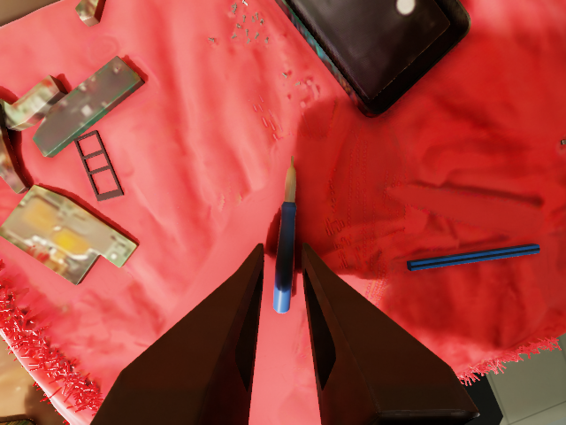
Could you tell me how long the dark elongated slab at (67,127) is in the real world?
A. 0.069 meters
B. 0.032 meters
C. 0.047 meters
D. 0.022 meters
Answer:
A. 0.069 meters
